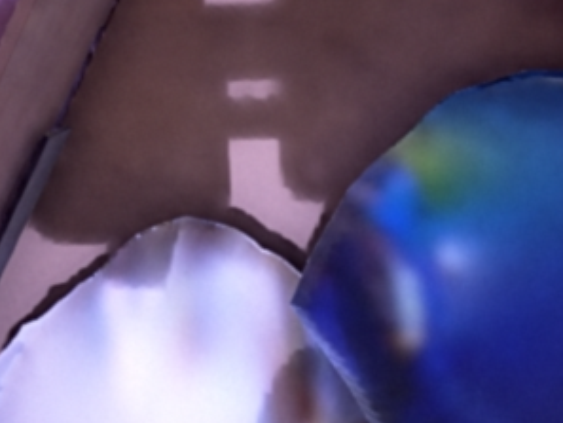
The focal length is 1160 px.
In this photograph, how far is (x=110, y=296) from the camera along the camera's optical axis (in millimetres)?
214

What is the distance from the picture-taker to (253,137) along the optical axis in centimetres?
22.6

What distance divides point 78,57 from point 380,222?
0.213ft

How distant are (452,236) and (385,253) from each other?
0.44 inches

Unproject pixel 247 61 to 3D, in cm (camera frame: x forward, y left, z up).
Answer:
(22.3, 0.6, 2.8)

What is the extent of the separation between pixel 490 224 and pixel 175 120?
0.07 m

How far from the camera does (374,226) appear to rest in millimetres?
192

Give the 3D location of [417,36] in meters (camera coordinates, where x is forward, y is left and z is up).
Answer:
(0.221, -0.026, 0.033)

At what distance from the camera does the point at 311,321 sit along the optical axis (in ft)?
0.65

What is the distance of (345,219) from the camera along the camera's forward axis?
0.655 feet

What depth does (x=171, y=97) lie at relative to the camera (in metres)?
0.23

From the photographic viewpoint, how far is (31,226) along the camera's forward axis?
0.758 ft

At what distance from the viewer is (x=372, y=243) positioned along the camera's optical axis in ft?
0.62

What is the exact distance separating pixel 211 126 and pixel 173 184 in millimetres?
14

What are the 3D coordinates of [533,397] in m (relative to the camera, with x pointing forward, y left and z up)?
(0.189, -0.042, -0.031)

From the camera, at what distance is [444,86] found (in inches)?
8.73
